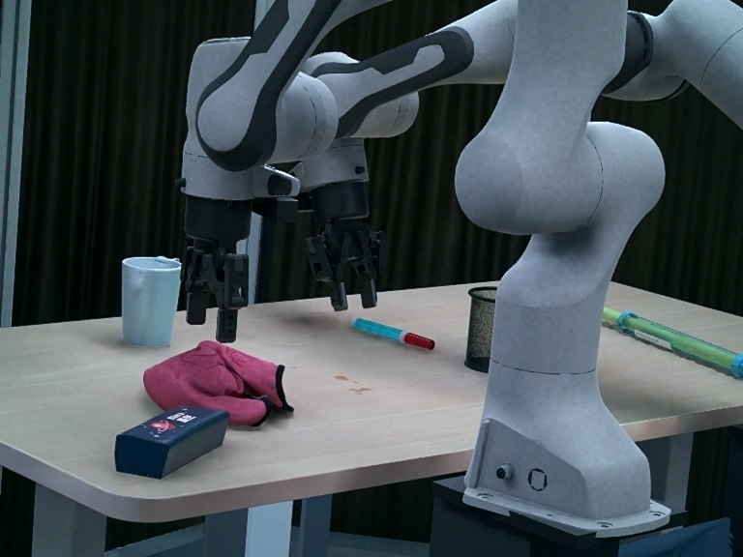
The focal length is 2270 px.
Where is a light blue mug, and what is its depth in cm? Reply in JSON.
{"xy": [149, 329], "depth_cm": 288.6}
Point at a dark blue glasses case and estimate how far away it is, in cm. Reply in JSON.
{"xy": [187, 425], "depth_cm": 239.1}
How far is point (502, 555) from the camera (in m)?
2.31
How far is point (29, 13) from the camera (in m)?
3.24
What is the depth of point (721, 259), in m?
3.62
